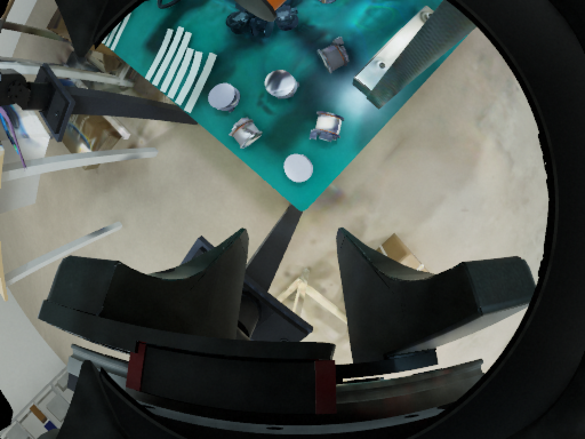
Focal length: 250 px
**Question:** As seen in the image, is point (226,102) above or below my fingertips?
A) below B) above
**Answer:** B)

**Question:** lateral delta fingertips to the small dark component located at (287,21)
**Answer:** 0.3in left

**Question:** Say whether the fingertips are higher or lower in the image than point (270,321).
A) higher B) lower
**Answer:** A)

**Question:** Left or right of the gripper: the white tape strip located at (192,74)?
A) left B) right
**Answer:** A)

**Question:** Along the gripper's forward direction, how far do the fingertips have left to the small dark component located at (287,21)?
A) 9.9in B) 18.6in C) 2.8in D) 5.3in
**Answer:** A)

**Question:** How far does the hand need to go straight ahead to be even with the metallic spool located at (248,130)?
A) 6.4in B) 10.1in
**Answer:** A)

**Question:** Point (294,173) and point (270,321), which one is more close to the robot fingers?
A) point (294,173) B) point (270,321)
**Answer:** A)

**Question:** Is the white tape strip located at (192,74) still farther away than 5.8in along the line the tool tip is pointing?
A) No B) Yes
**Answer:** B)

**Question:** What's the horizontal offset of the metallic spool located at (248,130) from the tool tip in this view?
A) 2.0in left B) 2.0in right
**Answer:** A)

